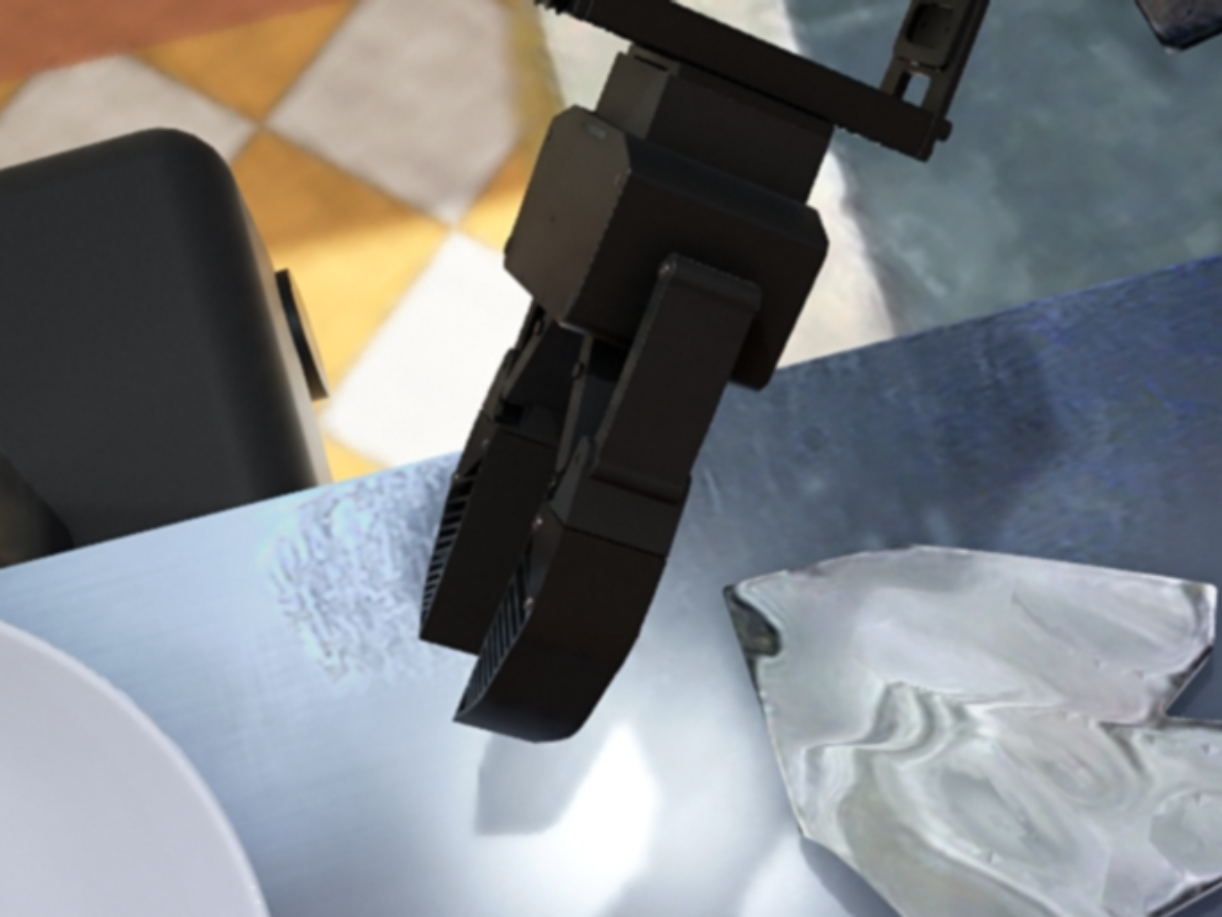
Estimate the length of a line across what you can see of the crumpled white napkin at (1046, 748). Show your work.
Real span ≈ 15.2 cm
Endpoints: (849, 556), (1200, 898)
Span in pixels = √((1200 - 849)² + (898 - 556)²) = 490 px
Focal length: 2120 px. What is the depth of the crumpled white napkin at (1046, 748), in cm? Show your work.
Depth = focal length · real span / span in pixels = 2120 · 15.2 / 490 = 65.8 cm
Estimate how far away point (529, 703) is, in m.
0.511
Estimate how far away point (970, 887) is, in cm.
62.2
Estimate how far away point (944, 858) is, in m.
0.614
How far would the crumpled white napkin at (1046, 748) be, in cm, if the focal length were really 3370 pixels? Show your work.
Depth = focal length · real span / span in pixels = 3370 · 15.2 / 490 = 104.5 cm
